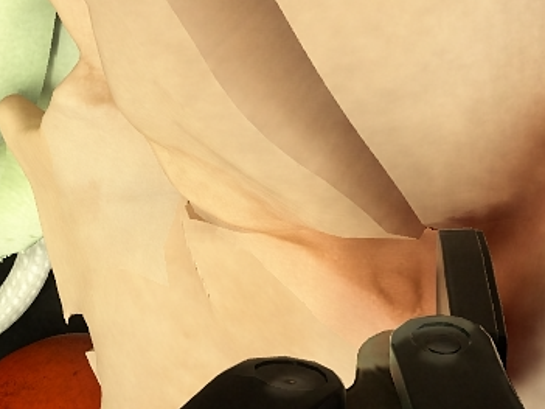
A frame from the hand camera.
Which object, the spot at pixel 83,179 or the spot at pixel 340,218, has more distance to the camera?
spot at pixel 83,179
More than 50 centimetres between the camera and the spot at pixel 339,330?
no
I'd like to know which is nearer the camera: the spot at pixel 385,104 or the spot at pixel 246,212.
spot at pixel 385,104
